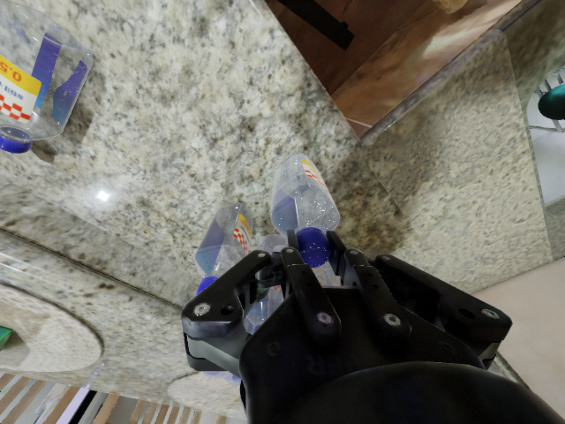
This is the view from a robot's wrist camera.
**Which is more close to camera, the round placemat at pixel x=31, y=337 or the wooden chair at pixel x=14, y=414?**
Pretty sure it's the round placemat.

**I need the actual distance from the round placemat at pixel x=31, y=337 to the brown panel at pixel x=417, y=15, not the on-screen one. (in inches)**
About 56.9 in, straight-line.

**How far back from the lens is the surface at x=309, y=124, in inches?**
The surface at x=309, y=124 sits about 11.2 in away.

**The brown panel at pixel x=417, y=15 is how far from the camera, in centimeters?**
I'd estimate 69.9 cm.

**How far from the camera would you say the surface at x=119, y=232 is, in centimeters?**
That's 38.6 cm.

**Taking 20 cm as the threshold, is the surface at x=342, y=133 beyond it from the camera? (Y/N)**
Y

